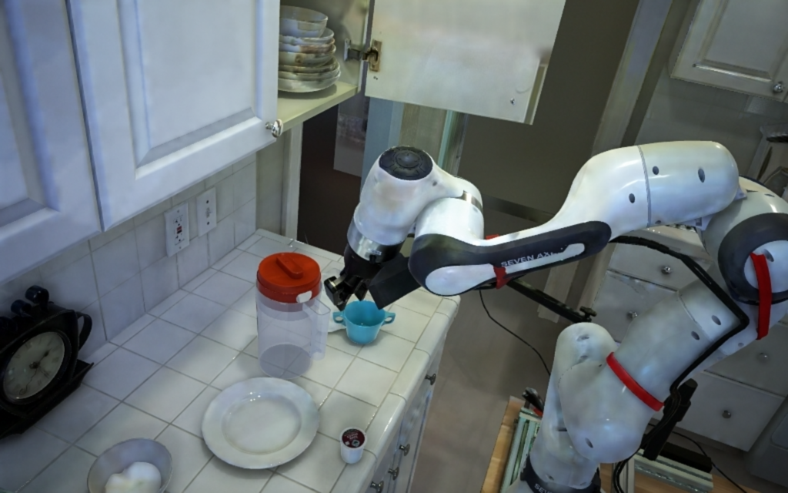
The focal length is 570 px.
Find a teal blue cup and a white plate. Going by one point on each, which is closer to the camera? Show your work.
Teal blue cup: pixel (365, 318), depth: about 134.7 cm
White plate: pixel (253, 427), depth: about 105.0 cm
Depths: 105.0 < 134.7
Answer: white plate
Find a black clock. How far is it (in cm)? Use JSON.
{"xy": [27, 382], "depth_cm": 96.7}
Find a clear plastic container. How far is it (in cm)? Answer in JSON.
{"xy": [291, 333], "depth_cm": 110.7}
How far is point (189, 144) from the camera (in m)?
0.796
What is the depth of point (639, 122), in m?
2.447
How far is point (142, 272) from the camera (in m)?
1.241
